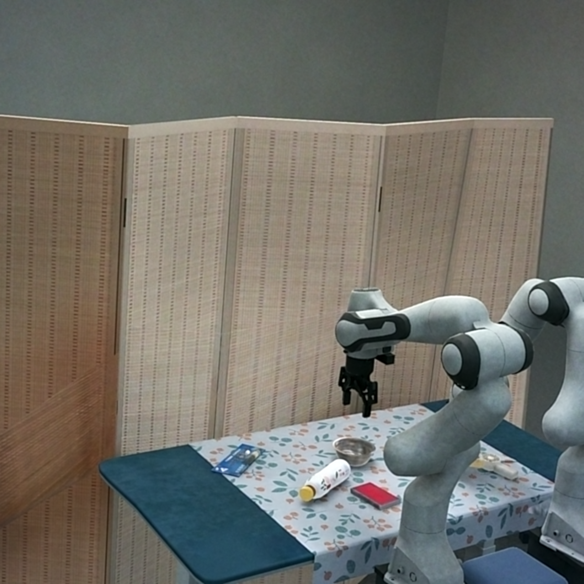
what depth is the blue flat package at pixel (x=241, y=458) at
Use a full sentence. From where the picture was taken, the blue flat package at pixel (x=241, y=458) is about 10.4 feet away.
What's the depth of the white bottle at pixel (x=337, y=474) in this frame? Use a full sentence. The distance from the camera to the white bottle at pixel (x=337, y=474) is 9.9 feet.
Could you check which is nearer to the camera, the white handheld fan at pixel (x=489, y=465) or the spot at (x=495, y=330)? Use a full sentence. Depth-wise, of the white handheld fan at pixel (x=489, y=465) and the spot at (x=495, y=330), the nearer is the spot at (x=495, y=330).
